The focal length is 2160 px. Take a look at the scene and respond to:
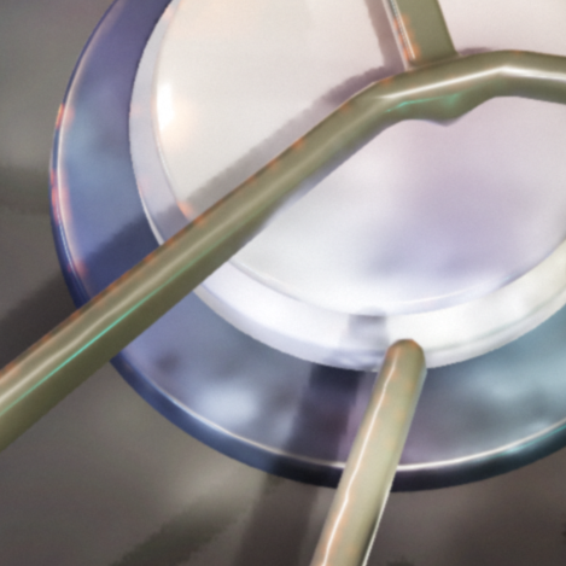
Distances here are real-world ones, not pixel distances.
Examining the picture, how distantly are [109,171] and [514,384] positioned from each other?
0.233ft

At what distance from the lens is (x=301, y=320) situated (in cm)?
30.9

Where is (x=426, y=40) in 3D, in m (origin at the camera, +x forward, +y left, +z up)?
(0.289, -0.019, 0.033)

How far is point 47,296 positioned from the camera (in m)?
0.334

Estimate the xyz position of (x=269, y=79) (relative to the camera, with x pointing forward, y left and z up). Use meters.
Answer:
(0.314, 0.002, 0.030)

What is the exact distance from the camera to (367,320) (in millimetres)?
308

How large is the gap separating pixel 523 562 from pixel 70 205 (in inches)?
3.45

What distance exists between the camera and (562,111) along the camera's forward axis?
31.2 cm

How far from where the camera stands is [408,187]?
30.7cm

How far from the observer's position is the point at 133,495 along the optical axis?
32.2 centimetres

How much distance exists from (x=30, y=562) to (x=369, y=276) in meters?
0.066

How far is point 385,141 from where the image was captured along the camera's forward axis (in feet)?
1.012

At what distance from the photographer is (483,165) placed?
308 mm

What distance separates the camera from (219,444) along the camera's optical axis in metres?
0.322

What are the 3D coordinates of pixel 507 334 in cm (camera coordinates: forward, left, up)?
(31.3, -3.2, -0.7)

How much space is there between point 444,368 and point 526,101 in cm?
4.1
